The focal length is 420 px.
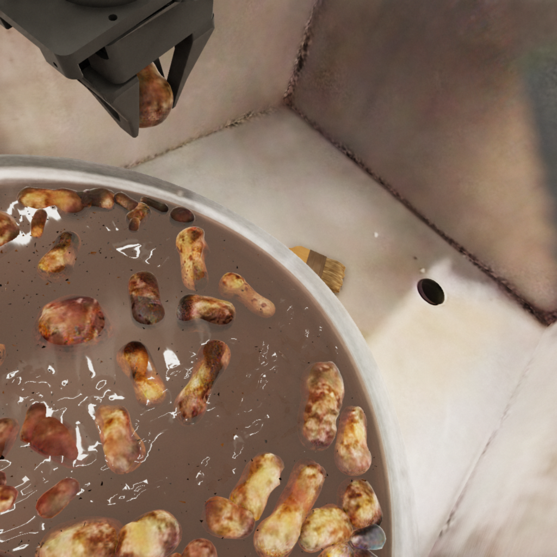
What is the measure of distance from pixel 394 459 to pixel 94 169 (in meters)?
0.382

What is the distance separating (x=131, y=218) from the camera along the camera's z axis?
40.4 centimetres

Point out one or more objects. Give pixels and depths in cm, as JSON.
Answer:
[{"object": "brown elongated food", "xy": [189, 250], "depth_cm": 39.8}, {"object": "blotchy elongated food", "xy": [125, 452], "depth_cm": 29.0}]

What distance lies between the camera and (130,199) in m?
0.416

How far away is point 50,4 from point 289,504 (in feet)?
1.054

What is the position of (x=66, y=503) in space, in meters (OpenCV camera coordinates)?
(-0.134, 0.143, 0.268)

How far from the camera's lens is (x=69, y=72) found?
18.6 centimetres

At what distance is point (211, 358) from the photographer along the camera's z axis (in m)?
0.344

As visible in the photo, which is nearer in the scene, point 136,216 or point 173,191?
point 136,216

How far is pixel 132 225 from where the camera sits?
0.398 meters

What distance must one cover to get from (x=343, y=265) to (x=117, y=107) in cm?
44.1

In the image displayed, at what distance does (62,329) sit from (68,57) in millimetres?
211

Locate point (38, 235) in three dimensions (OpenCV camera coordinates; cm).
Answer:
(-21.0, -3.7, 37.1)

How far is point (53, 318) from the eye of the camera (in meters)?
0.326

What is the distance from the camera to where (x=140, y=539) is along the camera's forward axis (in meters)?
0.262

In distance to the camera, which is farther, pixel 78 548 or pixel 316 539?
pixel 316 539

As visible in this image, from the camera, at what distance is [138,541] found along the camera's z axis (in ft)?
0.856

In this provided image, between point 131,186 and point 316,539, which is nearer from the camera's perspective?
point 316,539
